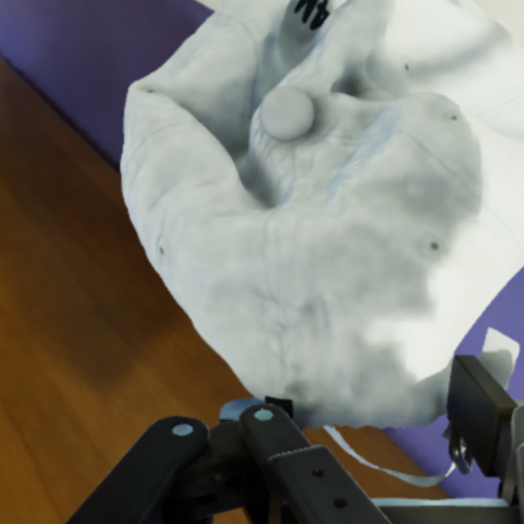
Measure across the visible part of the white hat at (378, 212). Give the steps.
True size ≈ 12.7 cm
Endpoints: (124, 119), (523, 265)
Apparent size = √((523 - 124)² + (265 - 119)²) = 425 px
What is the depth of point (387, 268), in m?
0.124
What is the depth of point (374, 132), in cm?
14.6
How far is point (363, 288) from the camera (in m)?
0.124
